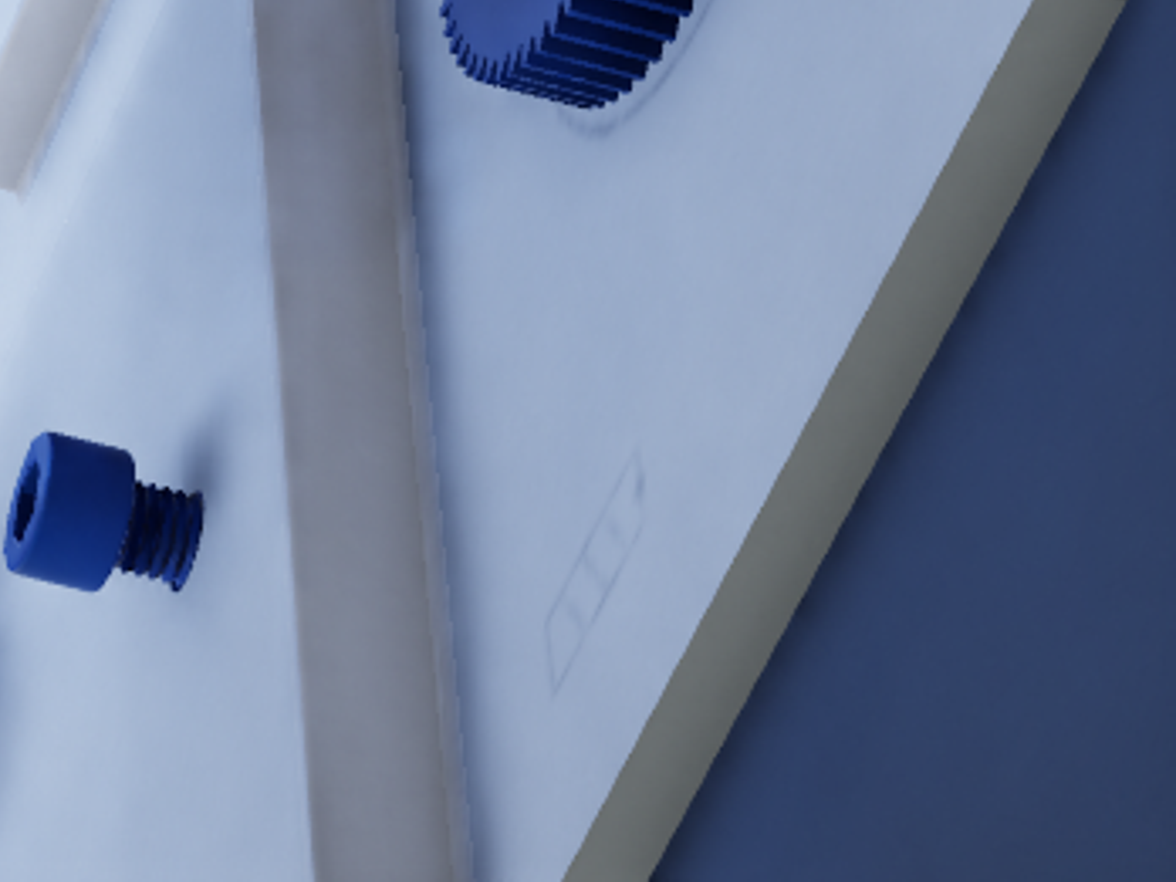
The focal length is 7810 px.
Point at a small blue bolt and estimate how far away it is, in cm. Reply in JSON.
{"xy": [65, 511], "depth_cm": 67.8}
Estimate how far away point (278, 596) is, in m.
0.653
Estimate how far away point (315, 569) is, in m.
0.653
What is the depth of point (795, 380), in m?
0.582
